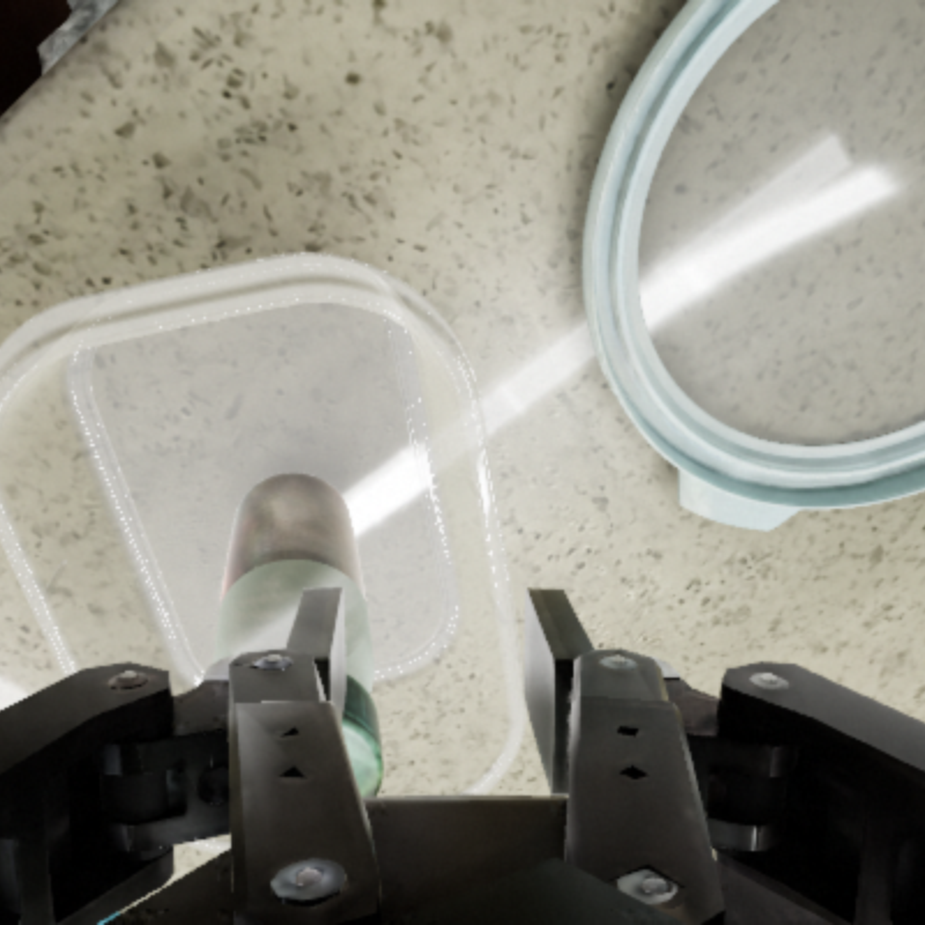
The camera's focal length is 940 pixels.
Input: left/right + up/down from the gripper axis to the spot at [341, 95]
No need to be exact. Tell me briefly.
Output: Shift 0.02 metres to the left and 0.12 metres up.
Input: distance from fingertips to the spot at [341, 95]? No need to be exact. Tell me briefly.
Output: It's 0.15 metres.
